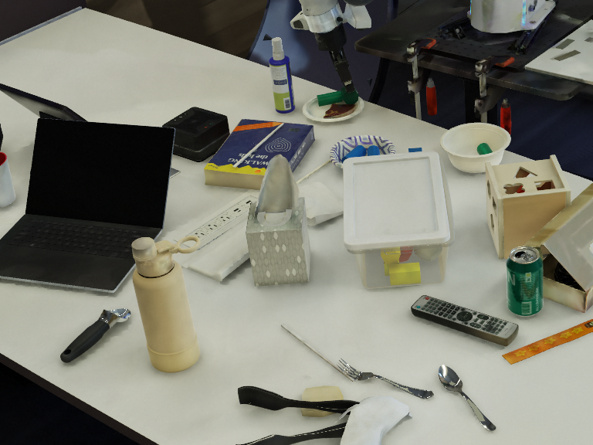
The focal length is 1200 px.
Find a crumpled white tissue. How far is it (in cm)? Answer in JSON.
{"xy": [382, 411], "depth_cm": 196.5}
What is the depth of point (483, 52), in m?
2.780
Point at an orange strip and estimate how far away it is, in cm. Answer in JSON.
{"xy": [587, 326], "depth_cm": 213.6}
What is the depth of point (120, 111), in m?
3.096
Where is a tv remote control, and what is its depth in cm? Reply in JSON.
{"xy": [473, 326], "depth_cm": 214.2}
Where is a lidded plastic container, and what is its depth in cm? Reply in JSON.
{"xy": [374, 203], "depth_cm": 234.9}
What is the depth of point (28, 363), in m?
2.237
